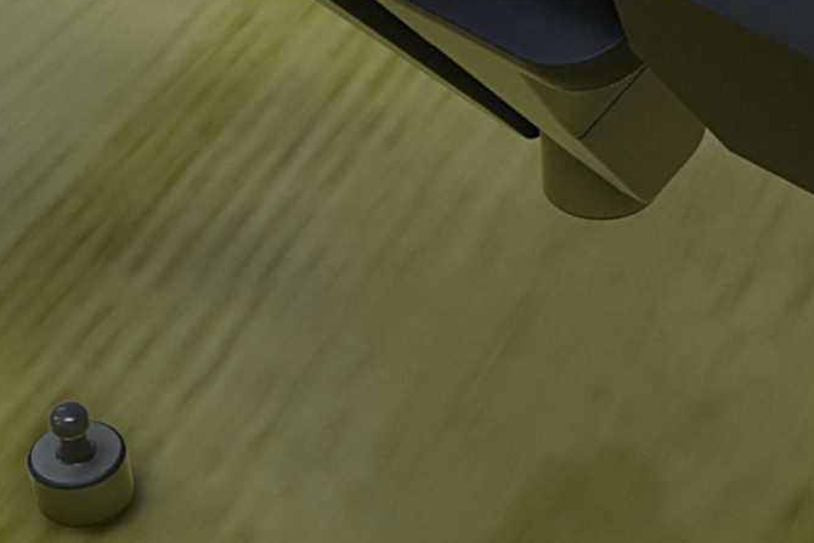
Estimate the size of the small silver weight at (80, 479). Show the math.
Actual size: about 1.5 cm
Edges: (65, 400), (90, 525)
Apparent size = sqrt((90 - 65)^2 + (525 - 400)^2) = 127 px
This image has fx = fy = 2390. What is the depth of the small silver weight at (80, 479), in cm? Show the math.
Distance = focal length * actual size / apparent size = 2390 * 1.5 / 127 = 28.2 cm
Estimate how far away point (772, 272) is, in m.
0.312
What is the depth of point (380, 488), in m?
0.283
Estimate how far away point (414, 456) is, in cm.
28.7
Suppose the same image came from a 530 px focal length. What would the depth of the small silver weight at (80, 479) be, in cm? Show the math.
Distance = focal length * actual size / apparent size = 530 * 1.5 / 127 = 6.3 cm
